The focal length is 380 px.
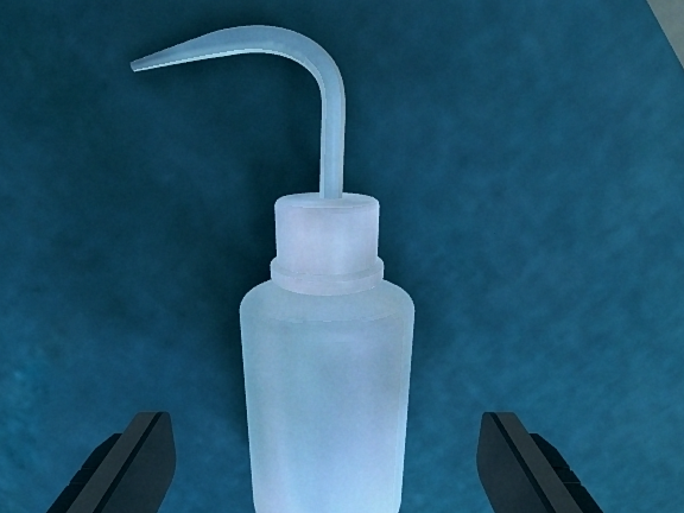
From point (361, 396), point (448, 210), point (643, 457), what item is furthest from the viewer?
point (643, 457)

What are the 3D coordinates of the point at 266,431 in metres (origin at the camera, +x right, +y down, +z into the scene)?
(-0.022, 0.052, 0.110)

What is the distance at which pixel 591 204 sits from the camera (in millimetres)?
134

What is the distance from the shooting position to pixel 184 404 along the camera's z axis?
0.15 m

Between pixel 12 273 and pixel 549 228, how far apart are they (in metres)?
0.20

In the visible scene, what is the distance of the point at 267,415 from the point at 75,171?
103 millimetres

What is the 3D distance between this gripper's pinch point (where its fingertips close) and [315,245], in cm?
5.3

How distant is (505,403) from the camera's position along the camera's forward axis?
0.514 feet

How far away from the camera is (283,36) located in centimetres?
9.8

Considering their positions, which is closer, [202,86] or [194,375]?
[202,86]

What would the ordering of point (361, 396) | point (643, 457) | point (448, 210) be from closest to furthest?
point (361, 396) < point (448, 210) < point (643, 457)

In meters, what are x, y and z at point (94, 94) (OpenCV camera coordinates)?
(-0.079, -0.052, 0.118)

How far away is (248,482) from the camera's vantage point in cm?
16.5

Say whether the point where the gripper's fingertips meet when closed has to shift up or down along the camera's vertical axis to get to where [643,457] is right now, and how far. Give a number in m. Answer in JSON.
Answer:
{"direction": "down", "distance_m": 0.039}

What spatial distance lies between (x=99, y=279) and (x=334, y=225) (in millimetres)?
98

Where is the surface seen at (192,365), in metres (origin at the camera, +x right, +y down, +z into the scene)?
(-0.059, 0.043, 0.147)

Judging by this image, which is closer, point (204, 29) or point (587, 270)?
point (204, 29)

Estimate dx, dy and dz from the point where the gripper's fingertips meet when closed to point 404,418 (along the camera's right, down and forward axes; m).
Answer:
(0.024, 0.003, 0.009)

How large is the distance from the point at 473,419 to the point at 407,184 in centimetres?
10.2

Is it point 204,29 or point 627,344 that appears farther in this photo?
point 627,344

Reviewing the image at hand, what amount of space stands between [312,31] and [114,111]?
0.225 ft

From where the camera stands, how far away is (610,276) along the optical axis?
14.2 cm

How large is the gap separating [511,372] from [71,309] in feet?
0.56

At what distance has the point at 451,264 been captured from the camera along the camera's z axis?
0.454 ft

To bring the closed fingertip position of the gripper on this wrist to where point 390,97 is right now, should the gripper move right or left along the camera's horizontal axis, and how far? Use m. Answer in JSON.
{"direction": "right", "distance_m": 0.020}

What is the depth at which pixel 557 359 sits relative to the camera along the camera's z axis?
0.497 ft

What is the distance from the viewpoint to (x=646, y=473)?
6.67 inches
